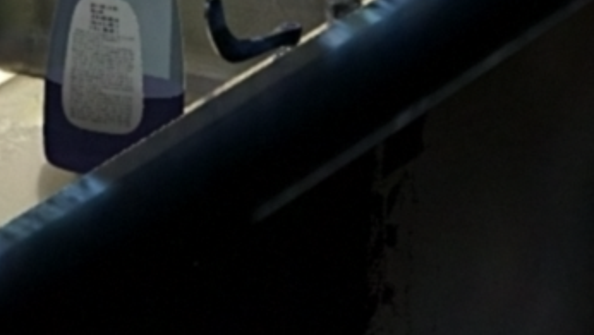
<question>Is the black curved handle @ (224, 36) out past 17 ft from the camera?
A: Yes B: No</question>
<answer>B: No</answer>
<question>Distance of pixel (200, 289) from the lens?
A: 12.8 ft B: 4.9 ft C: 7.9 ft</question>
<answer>A: 12.8 ft</answer>
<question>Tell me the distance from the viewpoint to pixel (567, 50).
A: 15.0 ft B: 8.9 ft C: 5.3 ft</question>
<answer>A: 15.0 ft</answer>
